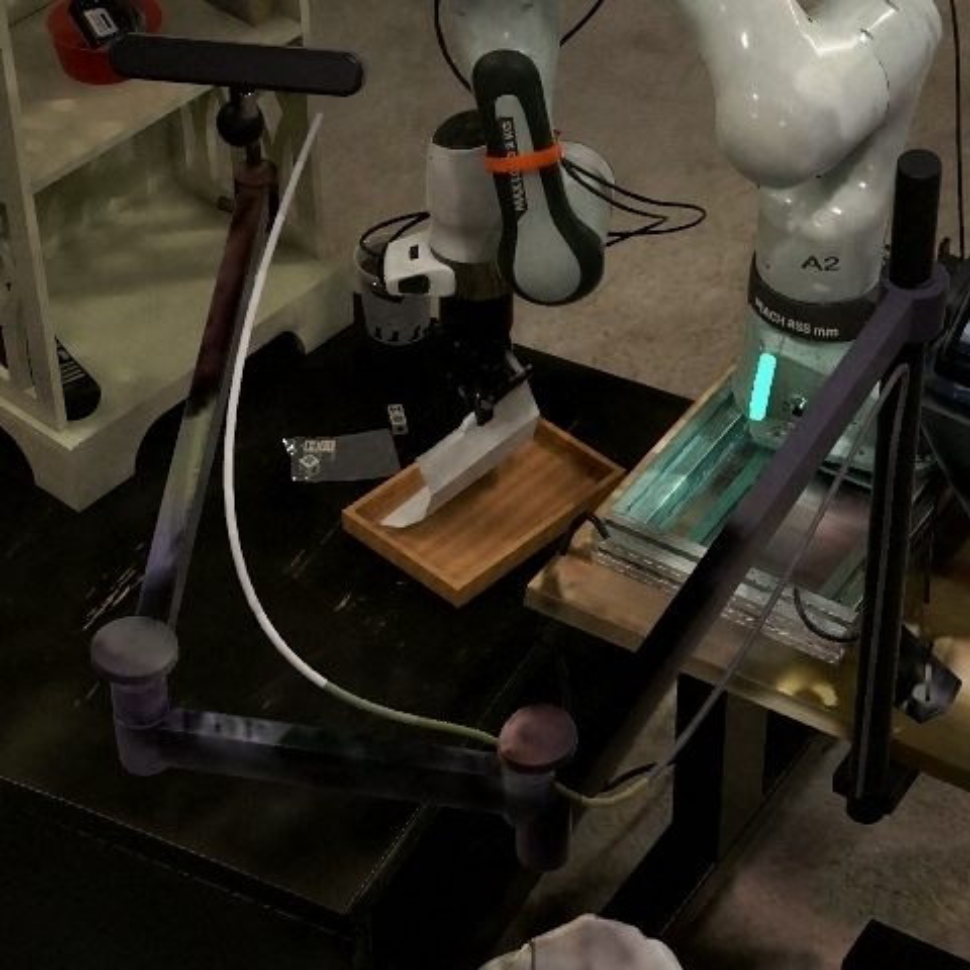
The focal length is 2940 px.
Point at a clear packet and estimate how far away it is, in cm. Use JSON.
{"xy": [324, 453], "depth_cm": 312.5}
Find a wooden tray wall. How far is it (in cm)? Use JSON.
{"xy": [358, 528], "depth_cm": 303.8}
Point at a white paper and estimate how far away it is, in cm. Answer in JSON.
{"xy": [445, 465], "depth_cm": 297.2}
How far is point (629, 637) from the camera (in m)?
2.525
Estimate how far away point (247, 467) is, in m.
3.129
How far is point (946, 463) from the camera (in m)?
2.476
